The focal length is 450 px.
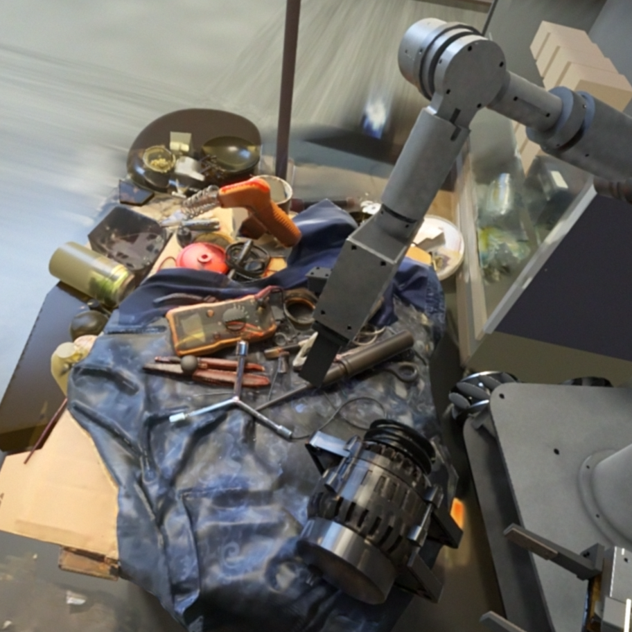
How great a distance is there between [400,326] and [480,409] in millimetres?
443

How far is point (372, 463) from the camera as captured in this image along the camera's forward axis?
489 mm

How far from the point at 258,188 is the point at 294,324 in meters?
0.22

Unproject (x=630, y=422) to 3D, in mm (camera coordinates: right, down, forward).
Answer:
(658, 222, 920)

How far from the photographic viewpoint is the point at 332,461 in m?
0.53

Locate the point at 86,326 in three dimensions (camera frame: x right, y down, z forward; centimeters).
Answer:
(-45.4, 2.1, 90.2)

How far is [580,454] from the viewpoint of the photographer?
857 mm

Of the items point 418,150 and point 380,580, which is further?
point 380,580

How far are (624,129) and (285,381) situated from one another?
0.51m

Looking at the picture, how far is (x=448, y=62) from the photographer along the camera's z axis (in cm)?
32.4

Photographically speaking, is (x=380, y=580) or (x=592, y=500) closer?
(x=380, y=580)

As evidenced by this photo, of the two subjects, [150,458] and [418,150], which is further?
[150,458]

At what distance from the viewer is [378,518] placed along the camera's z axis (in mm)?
455

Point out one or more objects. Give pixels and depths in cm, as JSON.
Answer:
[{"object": "orange multimeter", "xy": [215, 334], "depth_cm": 67.4}, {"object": "alternator", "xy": [367, 496], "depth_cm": 46.2}, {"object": "olive tin", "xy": [86, 265], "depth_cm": 111.1}, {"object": "red handled pliers", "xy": [211, 376], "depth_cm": 65.3}]

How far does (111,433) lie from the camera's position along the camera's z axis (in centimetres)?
58.2

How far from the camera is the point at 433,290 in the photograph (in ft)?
2.70

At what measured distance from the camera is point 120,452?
56.7 cm

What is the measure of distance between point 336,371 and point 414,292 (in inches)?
9.22
